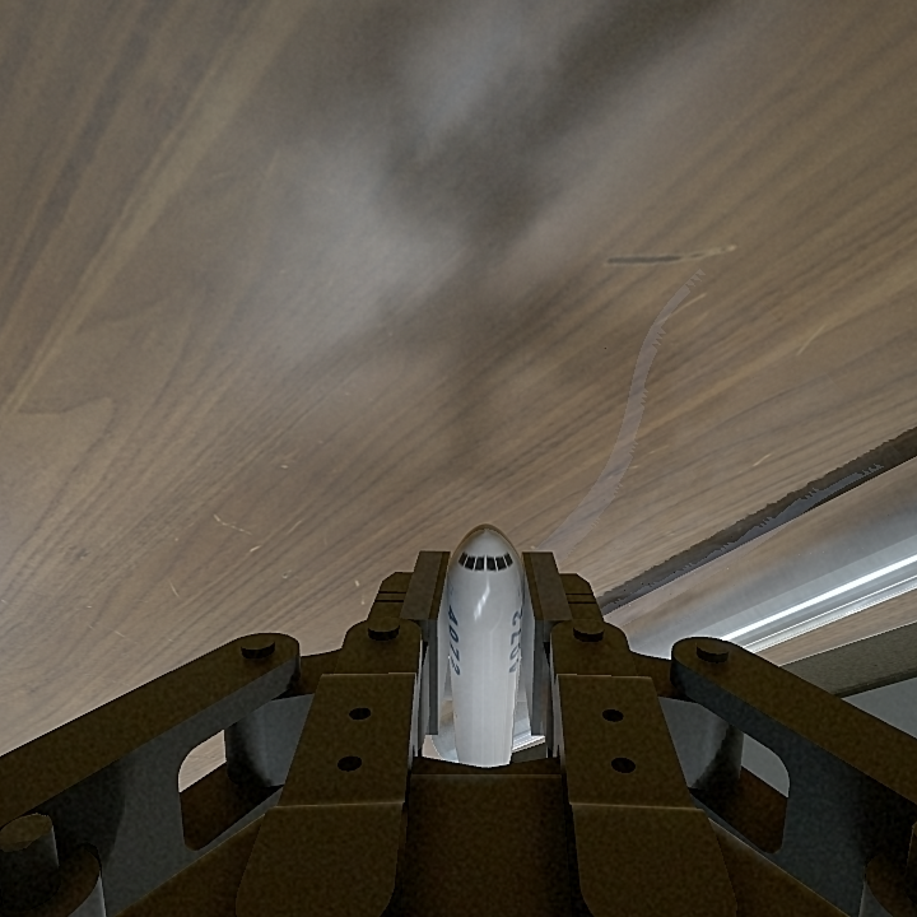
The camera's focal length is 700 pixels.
Operator: For a straight-on approach to the whitish-grey tube located at (722,438), what lateral and vertical repositioning does the gripper need first?
Robot: That's 3.3 inches right and 0.6 inches up.
Operator: Would the gripper still be short of the whitish-grey tube located at (722,438) after advancing 2 inches in the direction it points? Answer yes or no.
Robot: Yes.
